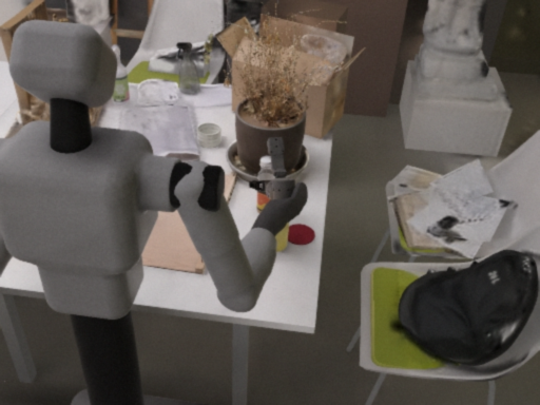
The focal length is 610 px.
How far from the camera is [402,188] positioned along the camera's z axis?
2461 mm

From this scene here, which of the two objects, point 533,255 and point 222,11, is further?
point 222,11

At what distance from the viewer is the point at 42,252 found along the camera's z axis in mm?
1113

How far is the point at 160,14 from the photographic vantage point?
3270 millimetres

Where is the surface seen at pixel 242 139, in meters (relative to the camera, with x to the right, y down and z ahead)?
(-0.089, -0.199, 1.948)

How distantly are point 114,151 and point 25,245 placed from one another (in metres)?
0.24

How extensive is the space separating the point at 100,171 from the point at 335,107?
136.6 centimetres

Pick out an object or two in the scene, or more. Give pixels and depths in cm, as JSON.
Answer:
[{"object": "small cup", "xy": [208, 134], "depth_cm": 211.3}, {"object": "red round coaster", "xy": [308, 235], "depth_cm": 180.0}, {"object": "dark plant pot", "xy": [269, 111], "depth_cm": 192.3}, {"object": "black backpack", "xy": [446, 311], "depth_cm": 180.8}]

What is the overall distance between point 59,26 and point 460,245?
158.9 centimetres

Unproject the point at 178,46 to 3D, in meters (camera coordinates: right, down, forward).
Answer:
(-0.348, -0.594, 2.346)

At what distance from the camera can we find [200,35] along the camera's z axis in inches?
128.95

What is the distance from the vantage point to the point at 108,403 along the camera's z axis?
1.45 meters

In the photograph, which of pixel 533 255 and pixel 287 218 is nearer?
pixel 287 218

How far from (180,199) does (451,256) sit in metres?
1.35

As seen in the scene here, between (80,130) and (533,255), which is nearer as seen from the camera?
(80,130)

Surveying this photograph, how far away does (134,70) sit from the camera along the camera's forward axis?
3151mm

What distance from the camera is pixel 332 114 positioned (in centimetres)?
224.7

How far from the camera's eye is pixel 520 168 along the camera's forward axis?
2.33 m
